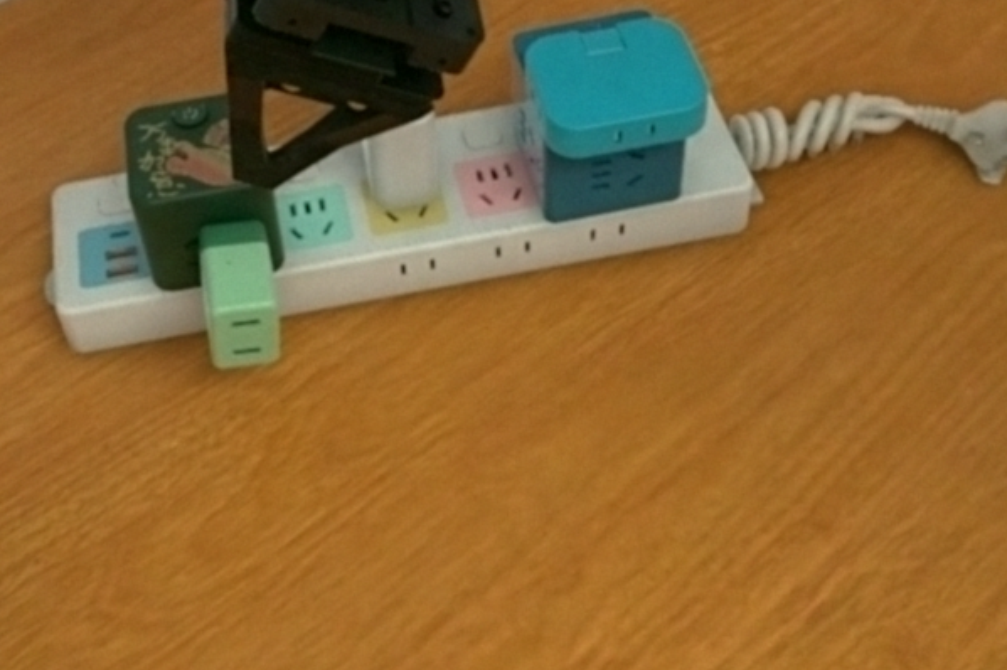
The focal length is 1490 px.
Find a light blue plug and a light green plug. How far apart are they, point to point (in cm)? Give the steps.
Light blue plug: at (652, 103), depth ≈ 56.6 cm
Light green plug: at (250, 313), depth ≈ 56.6 cm
Gap in the image plane ≈ 17.3 cm
Depth gap = 56.6 − 56.6 = 0.0 cm
Total distance = √(gap in the image plane² + depth gap²) = √(17.3² + 0.0²) = 17.3 cm
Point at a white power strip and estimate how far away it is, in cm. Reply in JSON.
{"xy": [320, 206], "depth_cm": 65.2}
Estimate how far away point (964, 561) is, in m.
0.538
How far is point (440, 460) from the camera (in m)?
0.588
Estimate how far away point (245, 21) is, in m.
0.416
